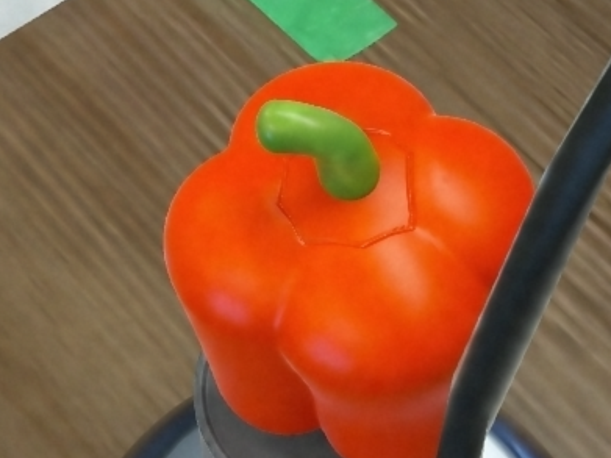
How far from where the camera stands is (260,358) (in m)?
0.28

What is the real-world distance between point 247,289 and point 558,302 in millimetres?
202

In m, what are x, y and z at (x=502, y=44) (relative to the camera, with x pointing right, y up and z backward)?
(0.048, 0.045, -0.500)

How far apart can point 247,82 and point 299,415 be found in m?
0.21

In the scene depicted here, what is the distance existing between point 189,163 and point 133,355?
0.05 metres

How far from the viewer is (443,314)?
26.4 centimetres

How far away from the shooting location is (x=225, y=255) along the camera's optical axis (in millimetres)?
267

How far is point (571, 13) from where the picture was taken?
0.51 m

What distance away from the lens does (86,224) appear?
47.2 centimetres

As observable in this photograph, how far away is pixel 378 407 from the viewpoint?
0.892 feet

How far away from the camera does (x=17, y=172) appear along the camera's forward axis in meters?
0.48

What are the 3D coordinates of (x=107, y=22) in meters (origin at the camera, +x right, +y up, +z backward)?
(-0.049, 0.051, -0.506)

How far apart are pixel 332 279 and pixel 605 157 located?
10.5 cm

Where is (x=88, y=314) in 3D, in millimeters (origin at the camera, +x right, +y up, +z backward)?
(-49, -19, -458)

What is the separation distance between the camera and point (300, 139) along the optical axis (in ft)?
0.84

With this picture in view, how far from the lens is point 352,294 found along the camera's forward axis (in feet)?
0.86
